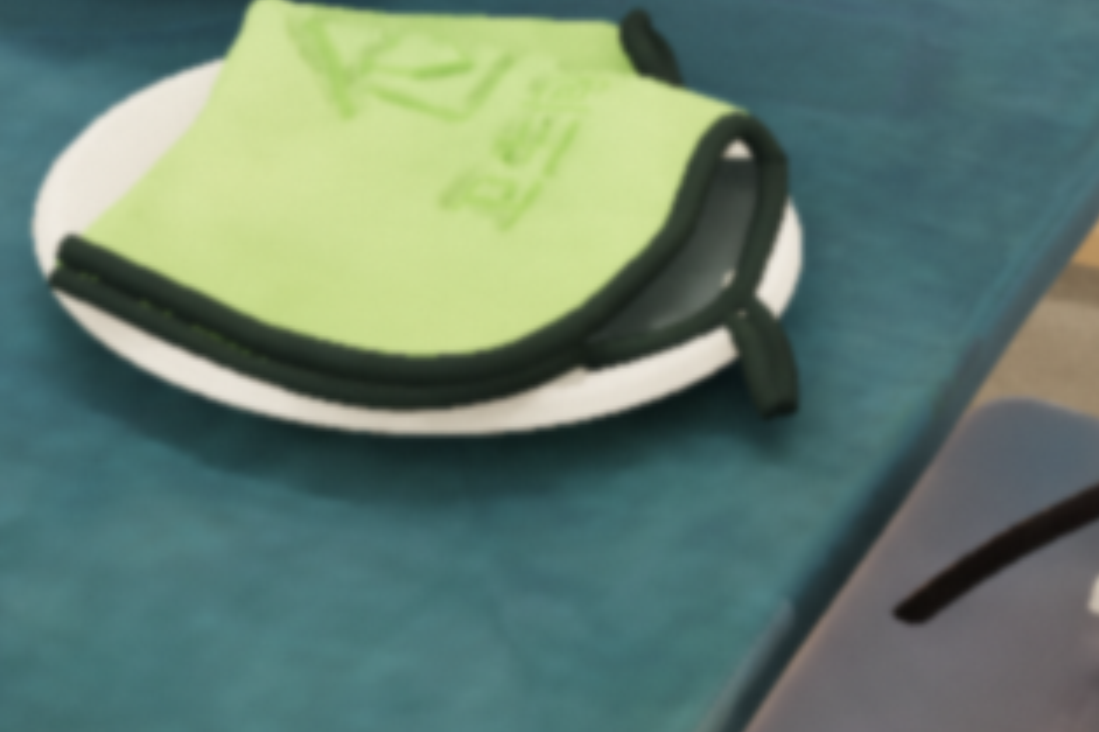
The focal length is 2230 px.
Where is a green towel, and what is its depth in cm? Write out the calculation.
Position in the image: (351, 236)
Edges: (126, 195), (783, 220)
Span in the image = √((783 − 126)² + (220 − 195)²) = 657 px
Physical span ≈ 17.5 cm
Distance from the camera = focal length × physical span ÷ span in the image = 2230 × 17.5 ÷ 657 = 59.4 cm
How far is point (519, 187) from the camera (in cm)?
60.7
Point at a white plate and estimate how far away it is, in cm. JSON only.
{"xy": [579, 404], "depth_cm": 53.3}
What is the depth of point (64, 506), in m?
0.520
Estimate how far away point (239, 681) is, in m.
0.475
